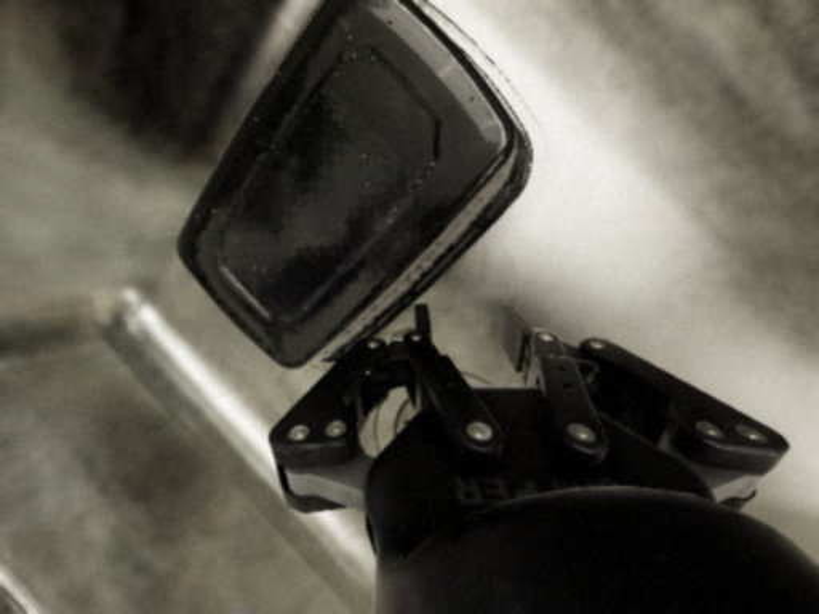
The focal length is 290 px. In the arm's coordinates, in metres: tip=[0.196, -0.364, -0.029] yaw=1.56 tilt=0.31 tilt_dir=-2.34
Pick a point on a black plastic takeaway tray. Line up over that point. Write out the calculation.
Black plastic takeaway tray: at (291, 168)
Where the gripper would land: (463, 311)
Gap right in the image ≈ -0.086 m
Gap up in the image ≈ 0.081 m
Image right, in the arm's axes = (cos(yaw), sin(yaw)) = (cos(1.56), sin(1.56)) = (0.011, 1.000)
Image up, in the arm's axes = (-sin(yaw), cos(yaw)) = (-1.000, 0.011)
Move = gap right · image right + gap up · image up = -0.086 · (0.011, 1.000) + 0.081 · (-1.000, 0.011) = (-0.082, -0.085) m
New position = tip + move = (0.196, -0.364) + (-0.082, -0.085) = (0.114, -0.449) m
Distance to move = √((-0.082)² + (-0.085)²) = 0.118 m
Lined up already (within 0.02 m)? 0.118 ≥ 0.02, so no
